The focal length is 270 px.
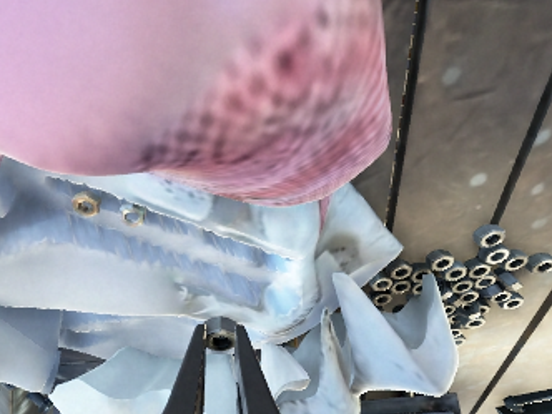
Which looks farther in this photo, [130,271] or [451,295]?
[451,295]

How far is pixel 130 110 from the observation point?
1.38 inches

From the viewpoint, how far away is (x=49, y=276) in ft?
0.42

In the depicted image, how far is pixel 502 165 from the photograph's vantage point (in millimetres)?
174

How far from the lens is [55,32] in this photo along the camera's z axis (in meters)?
0.03

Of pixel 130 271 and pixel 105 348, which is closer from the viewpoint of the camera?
pixel 130 271

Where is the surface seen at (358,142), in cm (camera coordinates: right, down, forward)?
(1.7, -1.5, 6.7)

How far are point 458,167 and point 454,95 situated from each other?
4.1cm

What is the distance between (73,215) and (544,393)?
46.1 centimetres

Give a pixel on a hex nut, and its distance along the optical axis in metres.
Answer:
(221, 340), 0.104 metres

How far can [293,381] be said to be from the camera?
0.573ft

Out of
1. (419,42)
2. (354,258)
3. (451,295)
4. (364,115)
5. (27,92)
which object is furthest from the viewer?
(451,295)

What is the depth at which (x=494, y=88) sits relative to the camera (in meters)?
0.15

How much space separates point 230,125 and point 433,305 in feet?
0.56

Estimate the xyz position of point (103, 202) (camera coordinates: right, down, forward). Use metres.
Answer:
(-0.095, -0.003, 0.131)

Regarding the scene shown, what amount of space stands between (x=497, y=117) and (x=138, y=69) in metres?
0.17

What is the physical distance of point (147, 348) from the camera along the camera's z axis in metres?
0.22

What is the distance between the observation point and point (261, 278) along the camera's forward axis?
0.17 metres
